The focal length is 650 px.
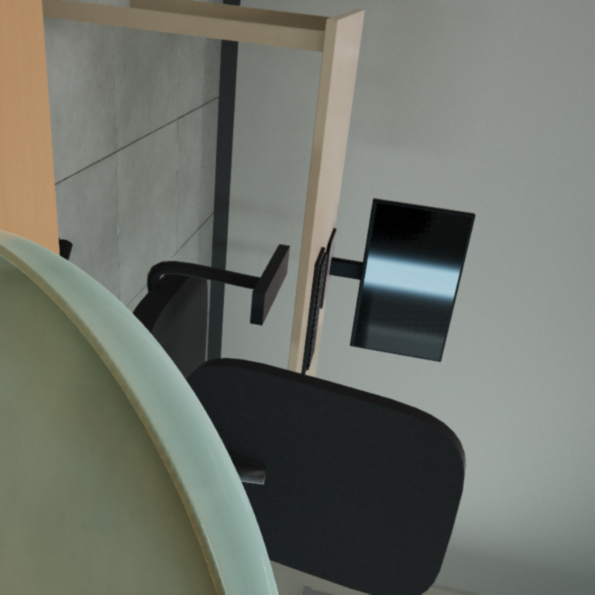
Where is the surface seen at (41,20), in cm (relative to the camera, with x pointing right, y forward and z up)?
(-11.5, 29.1, 12.5)

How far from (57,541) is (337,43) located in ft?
4.625

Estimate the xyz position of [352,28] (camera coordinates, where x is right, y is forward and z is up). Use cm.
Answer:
(14.7, 170.9, 71.2)

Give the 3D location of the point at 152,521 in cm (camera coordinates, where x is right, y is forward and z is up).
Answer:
(-3.2, 14.3, -5.0)

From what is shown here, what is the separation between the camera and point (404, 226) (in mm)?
2049

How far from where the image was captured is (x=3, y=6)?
0.862ft

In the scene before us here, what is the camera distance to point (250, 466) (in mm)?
1257

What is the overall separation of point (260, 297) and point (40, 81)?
37.56 inches

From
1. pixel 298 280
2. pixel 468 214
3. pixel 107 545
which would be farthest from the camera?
pixel 468 214

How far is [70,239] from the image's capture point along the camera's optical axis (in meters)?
1.904

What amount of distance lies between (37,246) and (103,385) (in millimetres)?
34

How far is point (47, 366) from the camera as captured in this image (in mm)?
157

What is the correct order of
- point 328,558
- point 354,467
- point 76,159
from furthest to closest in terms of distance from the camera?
point 76,159
point 328,558
point 354,467

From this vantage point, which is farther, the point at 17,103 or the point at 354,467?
the point at 354,467

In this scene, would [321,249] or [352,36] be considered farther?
[321,249]

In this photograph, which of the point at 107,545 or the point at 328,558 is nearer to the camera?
the point at 107,545

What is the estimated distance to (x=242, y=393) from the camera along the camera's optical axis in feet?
3.960

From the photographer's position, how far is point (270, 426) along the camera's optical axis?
121.7 centimetres

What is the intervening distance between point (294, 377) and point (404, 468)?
253 millimetres

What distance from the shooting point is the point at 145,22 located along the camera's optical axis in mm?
1462

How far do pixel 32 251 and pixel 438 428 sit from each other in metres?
1.044

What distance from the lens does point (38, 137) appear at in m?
0.304

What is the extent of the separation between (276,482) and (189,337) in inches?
18.02
